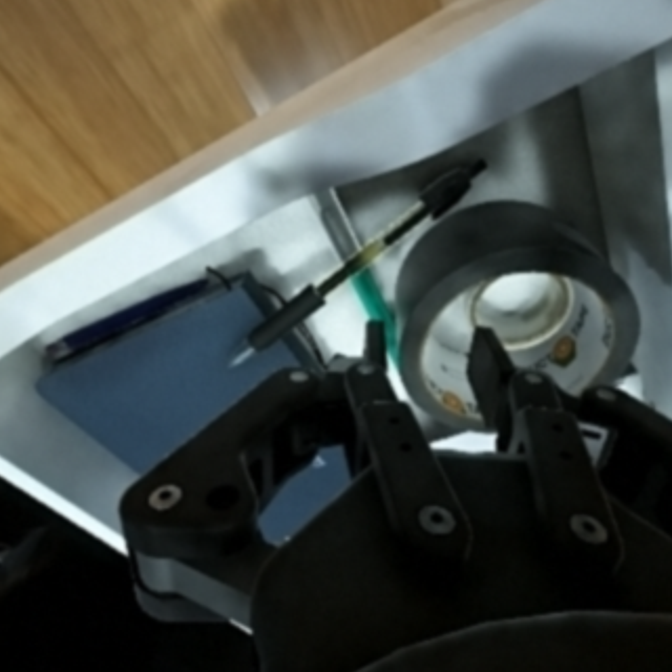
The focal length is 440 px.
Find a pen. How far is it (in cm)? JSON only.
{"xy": [439, 196], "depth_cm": 17.9}
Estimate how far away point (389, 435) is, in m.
0.091
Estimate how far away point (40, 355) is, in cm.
24.8
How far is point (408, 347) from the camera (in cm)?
18.3
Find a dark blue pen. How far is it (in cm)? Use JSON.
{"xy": [133, 313], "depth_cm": 22.3}
